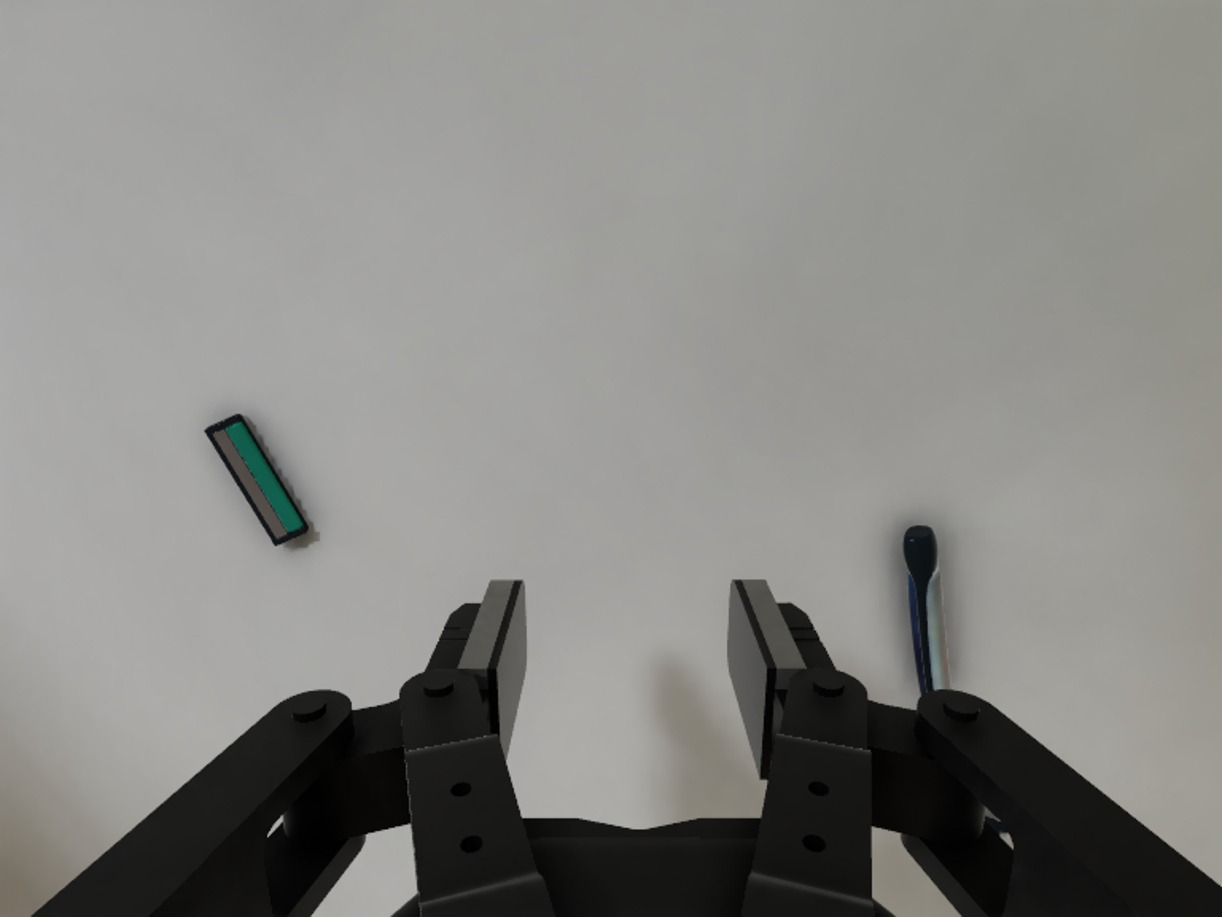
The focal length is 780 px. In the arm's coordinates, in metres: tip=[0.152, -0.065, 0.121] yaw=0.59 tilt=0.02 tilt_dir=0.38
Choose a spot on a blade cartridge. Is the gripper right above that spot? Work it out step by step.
Blade cartridge: pixel (263, 478)
Going straight down, the gripper lands at: (617, 509)
Error right in the picture ≈ -0.100 m
Error up in the picture ≈ 0.012 m
Picture right, in the arm's axes = (cos(yaw), sin(yaw)) = (cos(0.59), sin(0.59)) = (0.831, 0.556)
Picture up, in the arm's axes = (-sin(yaw), cos(yaw)) = (-0.556, 0.831)
Move = error right × picture right + error up × picture up = -0.100 × (0.831, 0.556) + 0.012 × (-0.556, 0.831) = (-0.090, -0.046) m
Target = tip + move = (0.152, -0.065) + (-0.090, -0.046) = (0.062, -0.111) m
Length of the move = √((-0.090)² + (-0.046)²) = 0.101 m
Lined up (within 0.02 m)? 0.101 ≥ 0.02, so no
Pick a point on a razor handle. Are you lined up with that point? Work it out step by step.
Razor handle: pixel (933, 615)
Going straight down, the gripper lands at: (617, 509)
Error right in the picture ≈ 0.093 m
Error up in the picture ≈ -0.030 m
Picture right, in the arm's axes = (cos(yaw), sin(yaw)) = (cos(0.59), sin(0.59)) = (0.831, 0.556)
Picture up, in the arm's axes = (-sin(yaw), cos(yaw)) = (-0.556, 0.831)
Move = error right × picture right + error up × picture up = 0.093 × (0.831, 0.556) + (-0.030) × (-0.556, 0.831) = (0.094, 0.027) m
Target = tip + move = (0.152, -0.065) + (0.094, 0.027) = (0.246, -0.038) m
Length of the move = √(0.094² + 0.027²) = 0.098 m
Lined up (within 0.02 m)? 0.098 ≥ 0.02, so no
